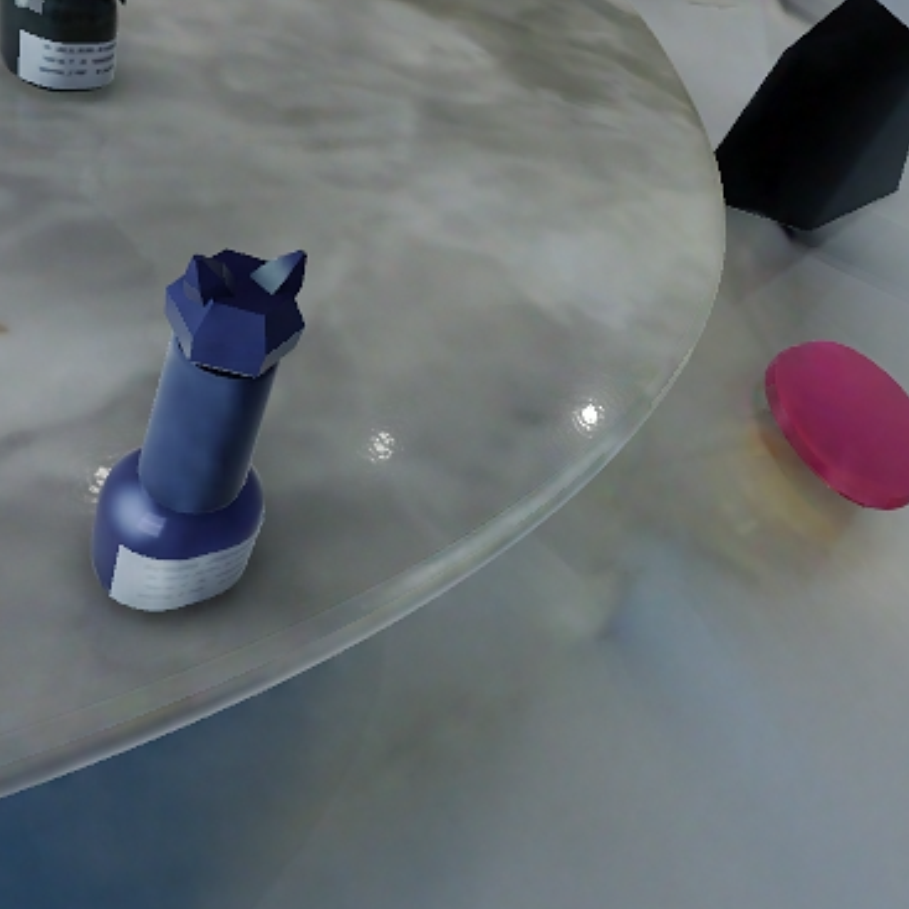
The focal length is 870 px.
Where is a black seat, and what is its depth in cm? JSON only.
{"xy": [855, 152], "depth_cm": 131.3}
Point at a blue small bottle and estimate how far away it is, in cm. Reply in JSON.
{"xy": [211, 553], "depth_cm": 18.5}
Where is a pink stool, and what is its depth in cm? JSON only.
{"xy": [843, 444], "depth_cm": 82.9}
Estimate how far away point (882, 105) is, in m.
1.29
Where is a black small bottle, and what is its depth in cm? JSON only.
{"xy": [43, 35], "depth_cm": 26.7}
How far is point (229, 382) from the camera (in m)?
0.15
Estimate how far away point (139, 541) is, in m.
0.18
